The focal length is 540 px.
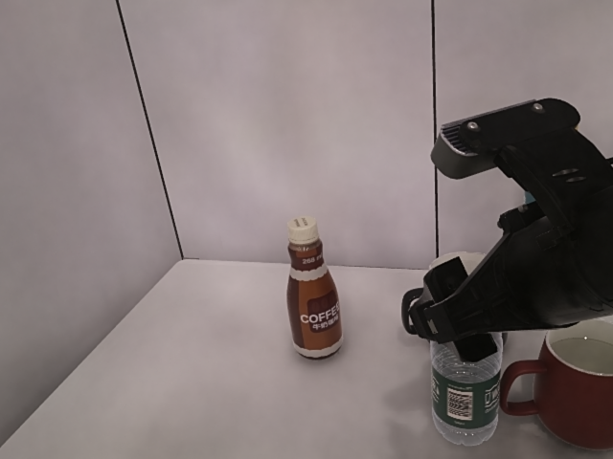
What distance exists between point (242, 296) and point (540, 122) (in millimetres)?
548

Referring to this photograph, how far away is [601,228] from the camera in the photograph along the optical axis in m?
0.226

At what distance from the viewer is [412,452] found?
490 millimetres

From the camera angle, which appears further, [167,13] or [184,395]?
[167,13]

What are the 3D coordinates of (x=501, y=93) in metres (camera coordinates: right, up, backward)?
(0.228, 0.160, -0.627)

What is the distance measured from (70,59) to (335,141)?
1.109ft

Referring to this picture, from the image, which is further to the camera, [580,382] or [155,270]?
[155,270]

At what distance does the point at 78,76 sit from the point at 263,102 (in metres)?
0.229

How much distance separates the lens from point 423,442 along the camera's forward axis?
0.499 m

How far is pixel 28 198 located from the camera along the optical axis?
629 mm

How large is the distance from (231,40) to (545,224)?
0.533 metres

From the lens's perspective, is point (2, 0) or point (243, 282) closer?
point (2, 0)

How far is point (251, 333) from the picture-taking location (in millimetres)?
682

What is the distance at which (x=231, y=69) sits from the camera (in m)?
0.709

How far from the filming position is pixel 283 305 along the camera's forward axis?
728 mm

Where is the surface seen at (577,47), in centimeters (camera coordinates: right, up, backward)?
(29.7, 20.0, -58.4)

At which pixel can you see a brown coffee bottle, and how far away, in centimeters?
(314, 325), 59.1 centimeters

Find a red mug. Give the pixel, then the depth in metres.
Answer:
(595,413), 0.439 metres

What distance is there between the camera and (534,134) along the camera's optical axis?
268 mm
